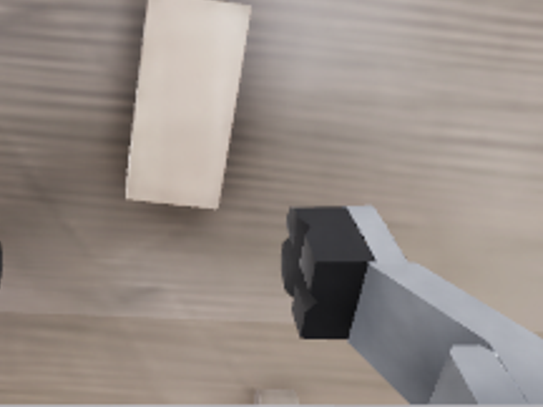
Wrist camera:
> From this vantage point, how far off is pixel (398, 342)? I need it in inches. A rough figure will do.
4 in.
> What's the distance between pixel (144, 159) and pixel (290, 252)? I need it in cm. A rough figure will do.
7 cm.
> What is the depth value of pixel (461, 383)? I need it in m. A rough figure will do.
0.08 m.
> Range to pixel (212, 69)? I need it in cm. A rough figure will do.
15 cm.
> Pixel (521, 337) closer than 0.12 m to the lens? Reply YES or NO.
YES.
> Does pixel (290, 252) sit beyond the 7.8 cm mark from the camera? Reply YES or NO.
YES.
